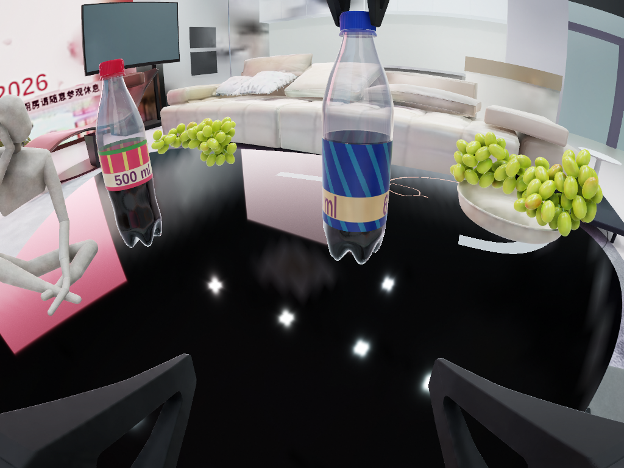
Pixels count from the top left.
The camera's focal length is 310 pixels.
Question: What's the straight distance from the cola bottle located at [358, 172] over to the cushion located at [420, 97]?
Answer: around 171 centimetres

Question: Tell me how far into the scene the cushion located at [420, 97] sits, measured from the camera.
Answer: around 167 centimetres

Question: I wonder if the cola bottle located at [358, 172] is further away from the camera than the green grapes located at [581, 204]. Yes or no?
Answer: no

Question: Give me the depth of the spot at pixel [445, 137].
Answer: around 137 centimetres

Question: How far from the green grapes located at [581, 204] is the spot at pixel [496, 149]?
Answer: around 16 centimetres

